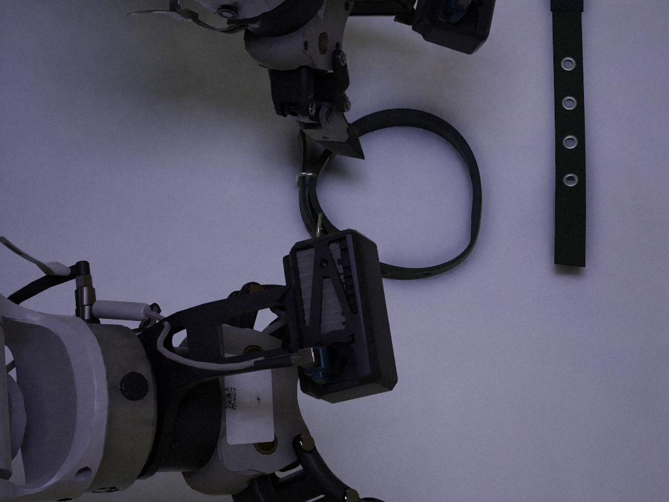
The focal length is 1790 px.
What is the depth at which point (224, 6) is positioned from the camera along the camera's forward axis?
0.952 metres

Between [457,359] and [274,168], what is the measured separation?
0.172m

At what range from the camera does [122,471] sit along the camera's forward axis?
77.7cm

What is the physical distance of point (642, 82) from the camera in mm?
1157

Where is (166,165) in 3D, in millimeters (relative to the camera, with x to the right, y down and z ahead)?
(-109, -55, 1158)

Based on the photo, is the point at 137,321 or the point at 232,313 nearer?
the point at 232,313

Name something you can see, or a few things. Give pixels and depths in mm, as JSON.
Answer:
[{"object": "straight black dog collar", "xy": [570, 90], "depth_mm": 1155}]

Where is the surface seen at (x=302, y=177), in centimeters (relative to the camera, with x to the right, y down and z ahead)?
(-2.0, -4.6, 112.7)

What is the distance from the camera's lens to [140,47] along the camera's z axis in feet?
3.891

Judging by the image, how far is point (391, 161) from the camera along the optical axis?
115.0cm

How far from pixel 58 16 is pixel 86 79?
0.051m

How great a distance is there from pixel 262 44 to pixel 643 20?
0.298 m

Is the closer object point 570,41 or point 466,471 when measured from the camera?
point 466,471

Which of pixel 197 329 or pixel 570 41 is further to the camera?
pixel 570 41

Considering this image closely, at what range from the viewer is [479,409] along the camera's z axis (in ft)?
3.595

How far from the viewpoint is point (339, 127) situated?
105.9 centimetres

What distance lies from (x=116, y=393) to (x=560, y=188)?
443 mm

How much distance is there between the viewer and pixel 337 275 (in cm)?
75.1
